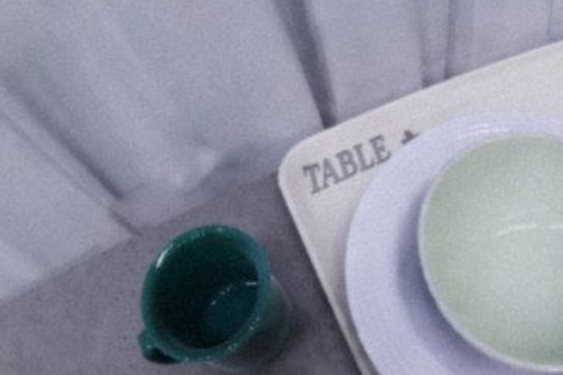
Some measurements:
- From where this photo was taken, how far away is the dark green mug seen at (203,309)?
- around 10.7 inches
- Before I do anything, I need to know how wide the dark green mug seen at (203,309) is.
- around 3.6 inches
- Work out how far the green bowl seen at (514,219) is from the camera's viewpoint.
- around 9.8 inches
